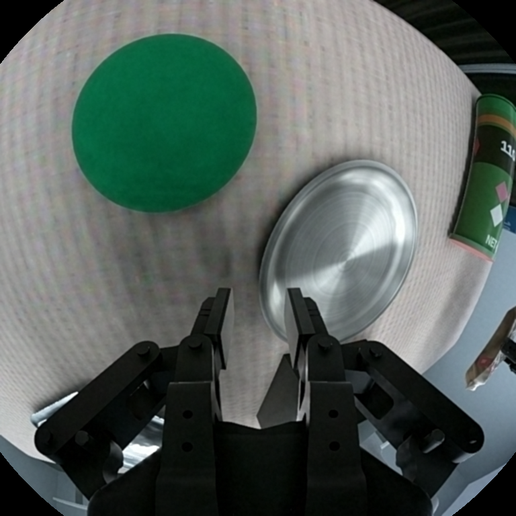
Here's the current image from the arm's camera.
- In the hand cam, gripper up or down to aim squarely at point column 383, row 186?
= up
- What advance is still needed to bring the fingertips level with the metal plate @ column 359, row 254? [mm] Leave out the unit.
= 52
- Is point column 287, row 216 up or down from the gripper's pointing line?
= up
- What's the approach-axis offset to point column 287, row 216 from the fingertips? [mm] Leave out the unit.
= 17
